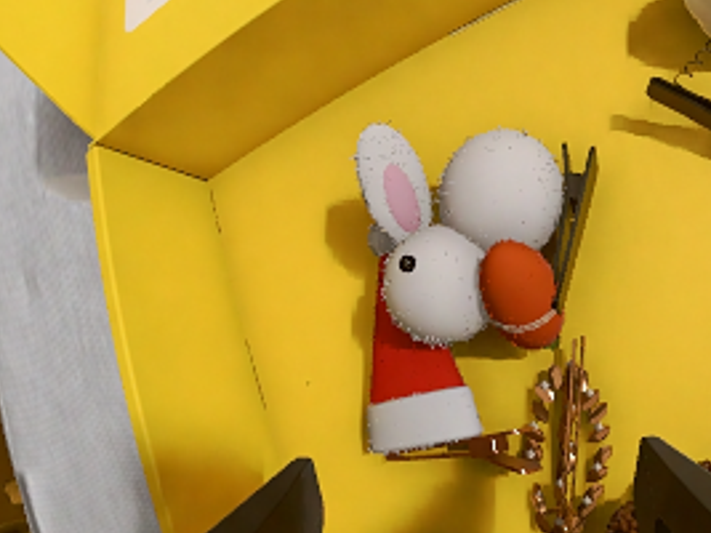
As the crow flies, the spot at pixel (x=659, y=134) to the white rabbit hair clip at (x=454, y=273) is 71 mm.
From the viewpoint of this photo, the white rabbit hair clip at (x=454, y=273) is 150 mm away.
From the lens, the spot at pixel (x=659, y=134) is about 159 mm away.
